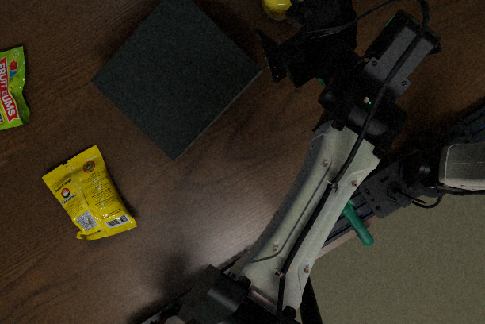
From end to end, how long is the yellow snack bag at <79, 178>? Measure in inches. No need to be exact.
6
The dark green box at <163, 79> — how wide is it in reality? Measure in inches. No need to be exact.
8
Tell me how wide the yellow snack bag at <79, 178> is. Measure in inches. No need to be exact.
4
